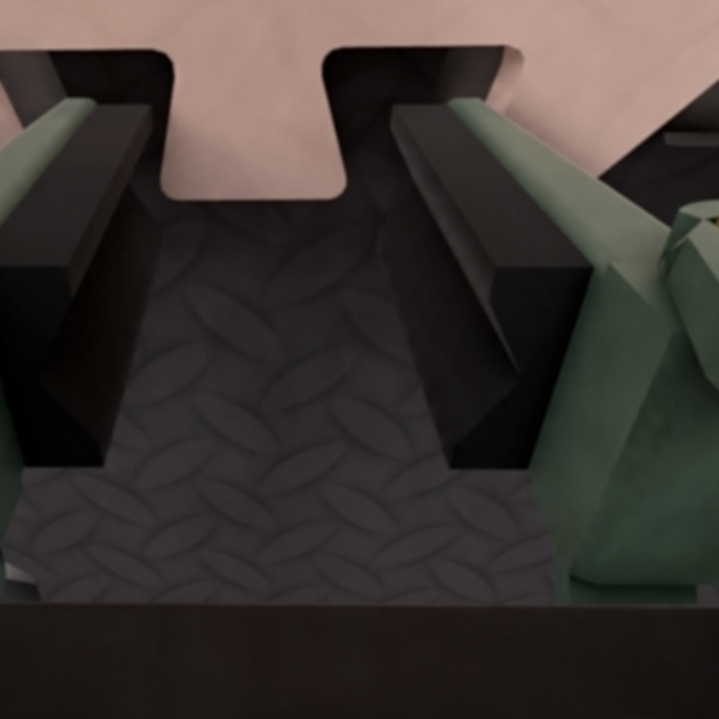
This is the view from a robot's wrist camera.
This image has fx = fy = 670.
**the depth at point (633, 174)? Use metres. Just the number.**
0.143

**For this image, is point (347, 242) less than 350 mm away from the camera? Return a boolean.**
True

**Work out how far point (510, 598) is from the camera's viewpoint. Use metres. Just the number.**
0.221

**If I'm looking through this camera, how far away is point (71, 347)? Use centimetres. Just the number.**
6.1

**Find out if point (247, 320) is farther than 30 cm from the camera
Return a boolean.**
False

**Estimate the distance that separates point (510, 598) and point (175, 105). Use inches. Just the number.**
7.4

